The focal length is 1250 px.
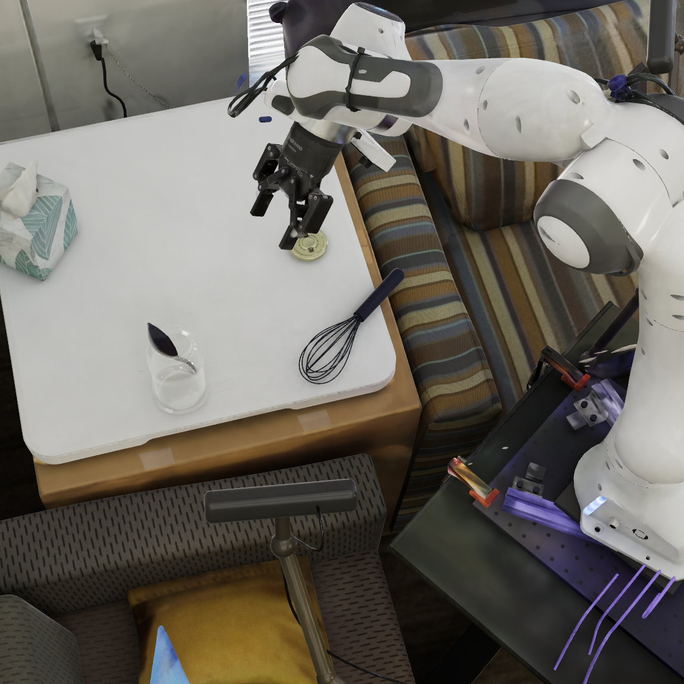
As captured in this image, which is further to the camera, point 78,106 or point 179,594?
point 78,106

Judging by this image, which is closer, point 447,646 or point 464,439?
point 464,439

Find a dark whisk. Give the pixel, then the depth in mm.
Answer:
[388, 284], 2052 mm

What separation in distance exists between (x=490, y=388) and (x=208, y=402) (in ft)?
1.530

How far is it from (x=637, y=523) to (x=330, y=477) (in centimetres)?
50.0

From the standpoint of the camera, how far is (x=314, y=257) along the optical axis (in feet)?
6.828

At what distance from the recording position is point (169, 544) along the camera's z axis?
1.907 m

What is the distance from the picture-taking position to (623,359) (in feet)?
6.247

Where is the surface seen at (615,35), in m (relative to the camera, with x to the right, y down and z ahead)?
(0.496, -0.556, 2.263)

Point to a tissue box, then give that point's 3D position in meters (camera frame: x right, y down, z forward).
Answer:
(12, 203), at (-0.517, -0.217, 1.944)

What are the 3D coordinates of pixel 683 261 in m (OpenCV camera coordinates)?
(0.345, -0.081, 1.266)

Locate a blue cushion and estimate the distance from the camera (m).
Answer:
(170, 669), 1.796 m

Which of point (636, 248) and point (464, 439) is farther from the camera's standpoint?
point (464, 439)

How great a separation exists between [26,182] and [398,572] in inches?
44.34

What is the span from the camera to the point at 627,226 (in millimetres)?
1250

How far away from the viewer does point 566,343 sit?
231.2 centimetres

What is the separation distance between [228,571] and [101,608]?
0.732ft

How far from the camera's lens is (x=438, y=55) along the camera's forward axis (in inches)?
87.34

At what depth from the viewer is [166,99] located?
280.0 centimetres

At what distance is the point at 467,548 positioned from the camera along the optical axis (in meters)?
1.807
